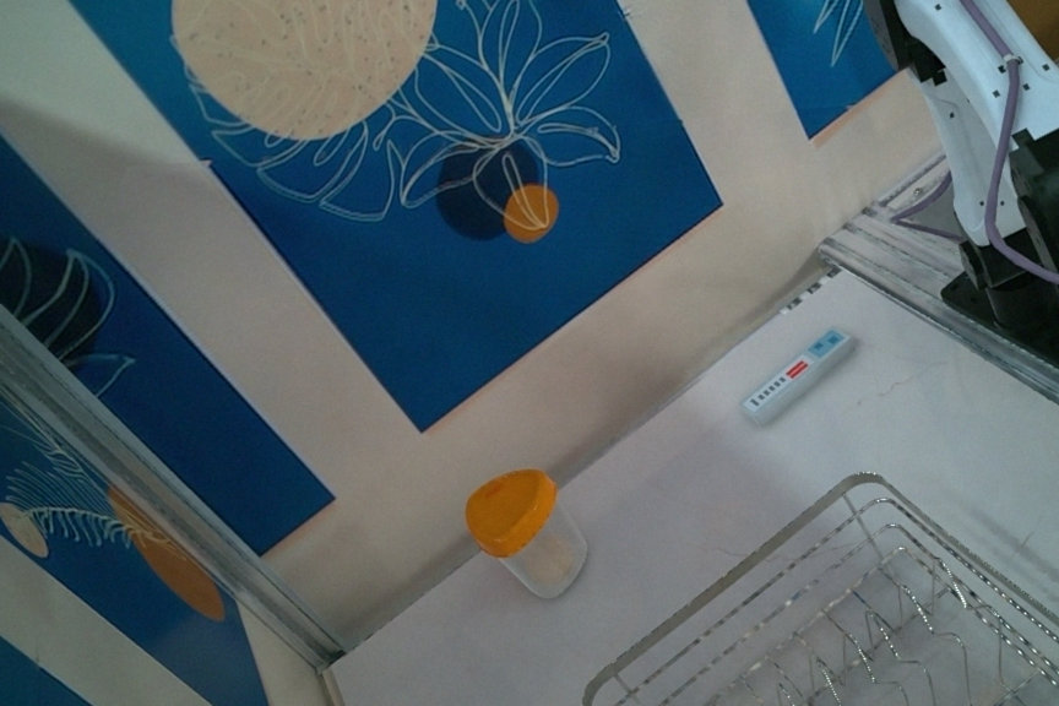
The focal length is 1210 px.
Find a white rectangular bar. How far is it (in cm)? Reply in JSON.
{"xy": [789, 387], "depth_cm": 125.0}
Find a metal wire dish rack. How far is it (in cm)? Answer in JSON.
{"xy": [845, 484], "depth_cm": 99.6}
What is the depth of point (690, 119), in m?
1.292
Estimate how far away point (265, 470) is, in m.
1.240
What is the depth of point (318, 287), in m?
1.185
